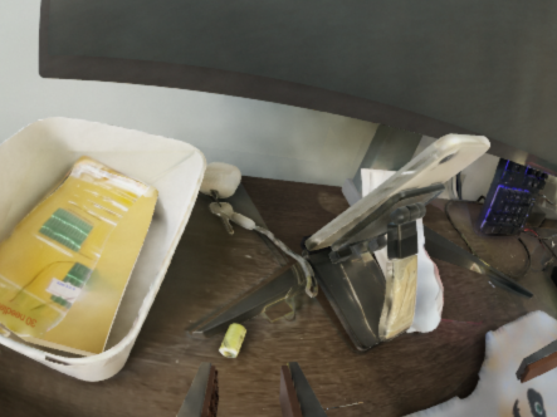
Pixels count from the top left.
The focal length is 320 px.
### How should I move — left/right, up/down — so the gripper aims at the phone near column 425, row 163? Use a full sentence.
Pointing the fingers straight at the phone near column 425, row 163 calls for a shift of 9.6 centimeters to the right and 10.3 centimeters up.

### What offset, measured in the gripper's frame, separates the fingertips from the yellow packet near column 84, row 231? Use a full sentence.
To bring the fingertips to the yellow packet, the gripper must move 12.5 centimeters to the left, 5.9 centimeters up and 9.6 centimeters forward.

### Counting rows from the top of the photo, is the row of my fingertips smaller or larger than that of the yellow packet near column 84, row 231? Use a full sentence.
The row number is larger for the fingertips.

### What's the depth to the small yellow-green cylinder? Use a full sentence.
The scene depth at the small yellow-green cylinder is 19.1 centimeters.

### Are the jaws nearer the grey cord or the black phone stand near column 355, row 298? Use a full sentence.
Between the black phone stand and the grey cord, the end-of-arm tool is nearest to the black phone stand.

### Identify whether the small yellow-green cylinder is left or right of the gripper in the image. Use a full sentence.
The lateral correction needed for the small yellow-green cylinder is to the left.

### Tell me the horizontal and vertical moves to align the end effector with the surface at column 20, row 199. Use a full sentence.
Lining the jaws up with the surface at column 20, row 199 requires a translation of 18.0 centimeters to the left and 8.3 centimeters up.

